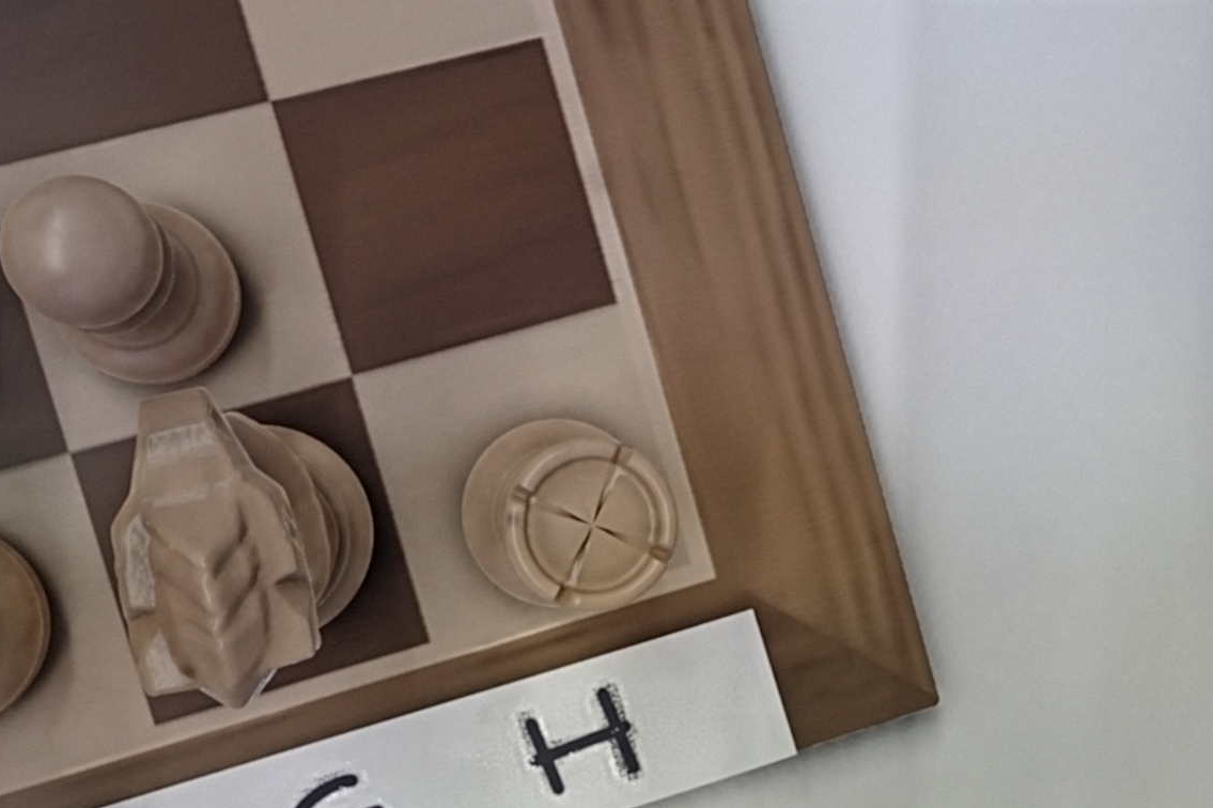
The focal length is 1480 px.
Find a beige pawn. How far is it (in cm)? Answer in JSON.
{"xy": [118, 268], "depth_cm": 15.7}
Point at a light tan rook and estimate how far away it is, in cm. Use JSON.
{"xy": [533, 516], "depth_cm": 16.3}
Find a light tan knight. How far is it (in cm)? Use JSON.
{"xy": [228, 494], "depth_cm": 14.0}
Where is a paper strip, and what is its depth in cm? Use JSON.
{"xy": [612, 707], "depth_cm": 21.6}
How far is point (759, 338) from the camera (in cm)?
22.0
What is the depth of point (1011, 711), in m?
0.242
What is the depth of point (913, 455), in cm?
23.8
